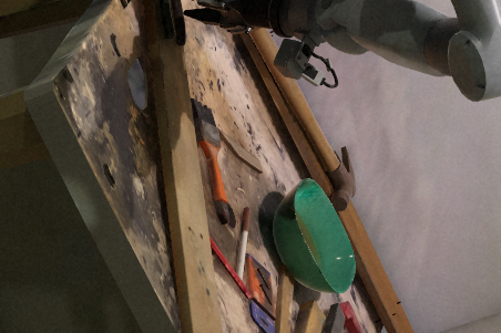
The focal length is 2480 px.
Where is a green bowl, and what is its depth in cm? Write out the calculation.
Position in the image: (312, 260)
Opposite edges: (287, 193), (337, 293)
Span in pixels = √((337 - 287)² + (293 - 193)²) = 112 px
Real span ≈ 16.7 cm
Distance = focal length × real span / span in pixels = 2480 × 16.7 / 112 = 369.8 cm
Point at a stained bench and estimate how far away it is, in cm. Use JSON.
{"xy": [28, 112], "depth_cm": 310.4}
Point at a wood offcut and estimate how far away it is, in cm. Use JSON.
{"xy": [308, 314], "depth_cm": 357.0}
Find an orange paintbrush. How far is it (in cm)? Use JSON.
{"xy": [203, 134], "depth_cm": 347.1}
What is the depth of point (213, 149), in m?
3.489
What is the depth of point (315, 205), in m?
3.697
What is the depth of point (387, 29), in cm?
313.0
